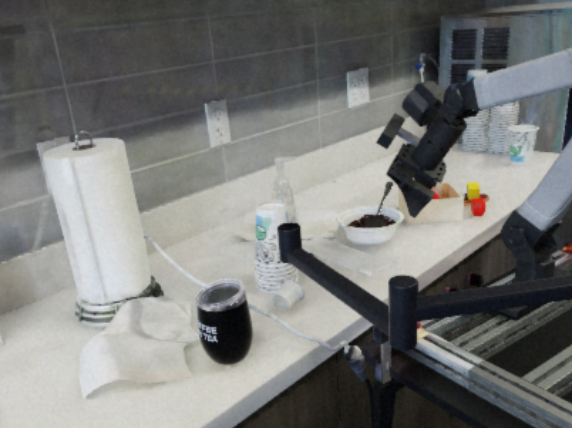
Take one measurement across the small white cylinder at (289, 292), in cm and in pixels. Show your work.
Actual size ≈ 6.4 cm
Edges: (276, 306), (300, 283)
Size in pixels = √((300 - 276)² + (306 - 283)²) = 33 px
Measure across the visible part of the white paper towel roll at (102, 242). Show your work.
Actual size ≈ 31.9 cm
Edges: (75, 138), (120, 308)
Size in pixels = √((120 - 75)² + (308 - 138)²) = 176 px
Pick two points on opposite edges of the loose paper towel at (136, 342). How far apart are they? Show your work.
Actual size ≈ 19.5 cm
Edges: (81, 353), (194, 331)
Size in pixels = √((194 - 81)² + (353 - 331)²) = 115 px
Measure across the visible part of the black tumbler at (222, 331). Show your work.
Actual size ≈ 8.5 cm
Edges: (199, 337), (251, 325)
Size in pixels = √((251 - 199)² + (337 - 325)²) = 53 px
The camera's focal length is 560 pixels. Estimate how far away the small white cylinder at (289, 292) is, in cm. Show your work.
Depth = focal length × actual size / size in pixels = 560 × 6.4 / 33 = 108.6 cm
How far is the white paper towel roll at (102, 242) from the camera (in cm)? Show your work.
Depth = focal length × actual size / size in pixels = 560 × 31.9 / 176 = 101.5 cm
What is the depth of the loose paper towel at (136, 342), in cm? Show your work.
Depth = focal length × actual size / size in pixels = 560 × 19.5 / 115 = 95.0 cm
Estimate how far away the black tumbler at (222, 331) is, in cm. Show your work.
Depth = focal length × actual size / size in pixels = 560 × 8.5 / 53 = 89.8 cm
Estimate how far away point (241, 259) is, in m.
1.297
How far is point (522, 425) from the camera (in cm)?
78.0
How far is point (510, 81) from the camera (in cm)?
90.0
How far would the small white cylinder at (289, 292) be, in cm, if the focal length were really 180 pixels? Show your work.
Depth = focal length × actual size / size in pixels = 180 × 6.4 / 33 = 34.9 cm
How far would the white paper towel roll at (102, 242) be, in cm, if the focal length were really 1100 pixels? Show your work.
Depth = focal length × actual size / size in pixels = 1100 × 31.9 / 176 = 199.4 cm
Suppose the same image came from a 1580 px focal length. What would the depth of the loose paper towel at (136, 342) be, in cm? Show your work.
Depth = focal length × actual size / size in pixels = 1580 × 19.5 / 115 = 267.9 cm
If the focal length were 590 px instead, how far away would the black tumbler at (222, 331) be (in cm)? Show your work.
Depth = focal length × actual size / size in pixels = 590 × 8.5 / 53 = 94.6 cm
